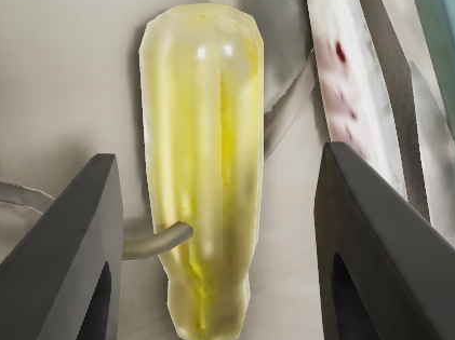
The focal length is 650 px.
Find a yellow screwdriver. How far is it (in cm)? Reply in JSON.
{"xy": [187, 132], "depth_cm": 10.1}
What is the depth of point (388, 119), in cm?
11.9
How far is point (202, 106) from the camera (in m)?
0.099
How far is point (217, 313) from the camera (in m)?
0.117
